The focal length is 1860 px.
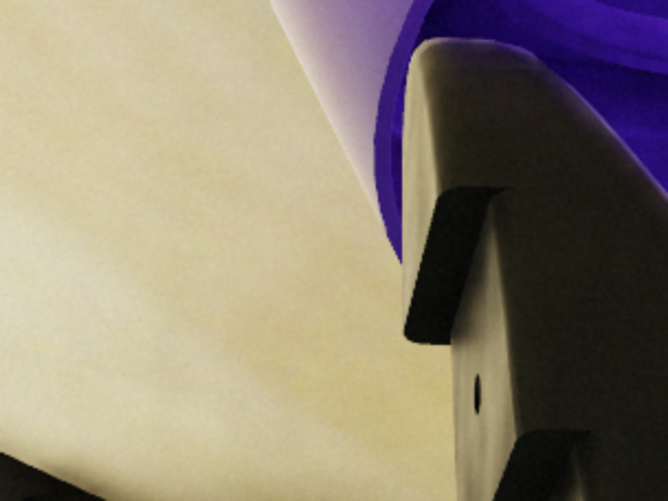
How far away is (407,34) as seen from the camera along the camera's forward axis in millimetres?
100

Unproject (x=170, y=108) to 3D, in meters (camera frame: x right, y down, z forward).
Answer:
(-0.015, -0.013, 0.168)

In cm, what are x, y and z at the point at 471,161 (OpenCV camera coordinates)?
(0.5, -0.3, 7.1)

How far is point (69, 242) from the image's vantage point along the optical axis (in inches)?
7.19

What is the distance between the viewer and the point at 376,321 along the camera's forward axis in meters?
0.20

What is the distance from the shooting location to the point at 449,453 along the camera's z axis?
229 mm

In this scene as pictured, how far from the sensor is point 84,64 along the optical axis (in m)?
0.16

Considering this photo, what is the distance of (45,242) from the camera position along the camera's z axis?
182 mm

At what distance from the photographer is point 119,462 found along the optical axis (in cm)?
22.1

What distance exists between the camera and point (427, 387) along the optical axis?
0.21 meters

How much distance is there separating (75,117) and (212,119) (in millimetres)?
12

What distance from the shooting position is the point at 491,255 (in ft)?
0.23

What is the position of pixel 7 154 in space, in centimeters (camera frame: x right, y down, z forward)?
(-3.0, -0.9, 17.0)

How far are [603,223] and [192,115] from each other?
0.10 meters
